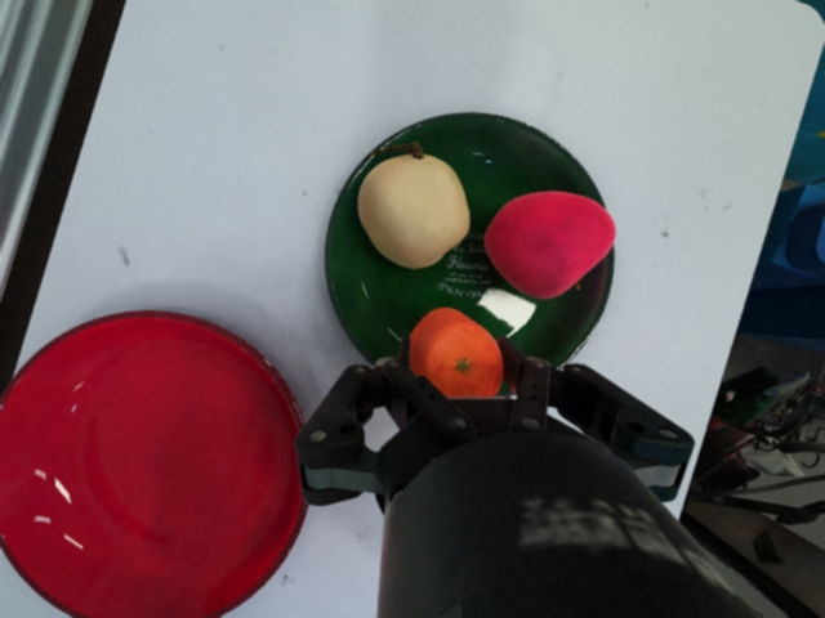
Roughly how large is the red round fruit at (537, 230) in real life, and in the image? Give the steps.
True span ~ 7.1 cm
Edge pixels: (505, 204), (588, 271)
Apparent span = sqrt((588 - 505)**2 + (271 - 204)**2) = 107 px
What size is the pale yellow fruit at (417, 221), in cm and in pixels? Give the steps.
True span ~ 8.8 cm
Edge pixels: (392, 145), (432, 265)
Apparent span = sqrt((432 - 392)**2 + (265 - 145)**2) = 126 px
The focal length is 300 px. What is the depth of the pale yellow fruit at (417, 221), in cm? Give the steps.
Distance from the camera = focal length * true span / apparent span = 300 * 8.8 / 126 = 21.0 cm
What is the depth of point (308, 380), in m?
0.263
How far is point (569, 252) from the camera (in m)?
0.181
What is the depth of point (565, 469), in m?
0.062
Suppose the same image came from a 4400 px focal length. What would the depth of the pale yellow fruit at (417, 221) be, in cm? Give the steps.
Distance from the camera = focal length * true span / apparent span = 4400 * 8.8 / 126 = 307.3 cm
